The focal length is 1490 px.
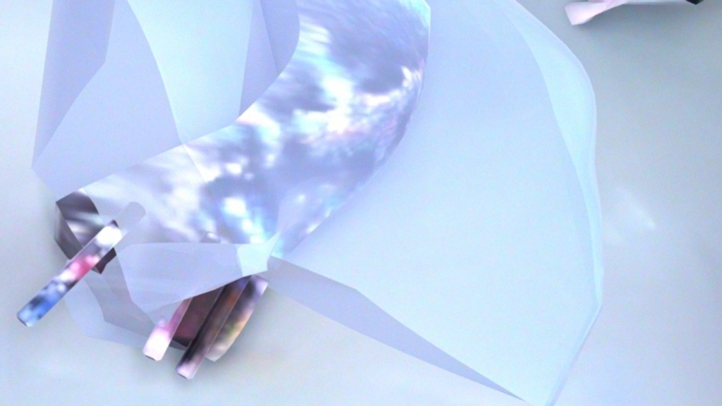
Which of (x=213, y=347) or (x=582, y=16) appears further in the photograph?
(x=582, y=16)

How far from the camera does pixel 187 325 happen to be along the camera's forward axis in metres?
0.444

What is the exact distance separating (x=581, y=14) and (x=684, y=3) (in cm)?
3.9

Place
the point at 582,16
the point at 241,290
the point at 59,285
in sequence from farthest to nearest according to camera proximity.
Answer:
1. the point at 582,16
2. the point at 241,290
3. the point at 59,285

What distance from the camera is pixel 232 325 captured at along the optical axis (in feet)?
1.481

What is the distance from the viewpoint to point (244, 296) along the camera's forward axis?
45.8cm

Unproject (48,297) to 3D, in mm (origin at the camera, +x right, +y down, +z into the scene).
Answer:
(-88, 27, 419)

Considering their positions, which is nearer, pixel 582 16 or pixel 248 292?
pixel 248 292

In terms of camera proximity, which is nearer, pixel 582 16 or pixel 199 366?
pixel 199 366

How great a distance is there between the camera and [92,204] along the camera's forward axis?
445mm

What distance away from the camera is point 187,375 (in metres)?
0.439

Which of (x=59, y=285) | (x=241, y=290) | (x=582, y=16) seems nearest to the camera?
(x=59, y=285)

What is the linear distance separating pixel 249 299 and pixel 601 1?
196 millimetres

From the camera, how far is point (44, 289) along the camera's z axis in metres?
0.421

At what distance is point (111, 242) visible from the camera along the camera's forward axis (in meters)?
0.431

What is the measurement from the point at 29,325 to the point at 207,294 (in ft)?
0.193

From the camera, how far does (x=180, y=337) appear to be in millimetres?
443

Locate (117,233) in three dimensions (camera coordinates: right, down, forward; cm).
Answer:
(-7.1, 0.9, 43.2)

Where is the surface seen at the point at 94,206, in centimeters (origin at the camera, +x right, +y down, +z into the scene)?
(-8.0, 0.1, 44.5)

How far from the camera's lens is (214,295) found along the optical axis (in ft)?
1.484

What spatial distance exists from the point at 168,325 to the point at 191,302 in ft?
0.057

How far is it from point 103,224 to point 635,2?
229mm
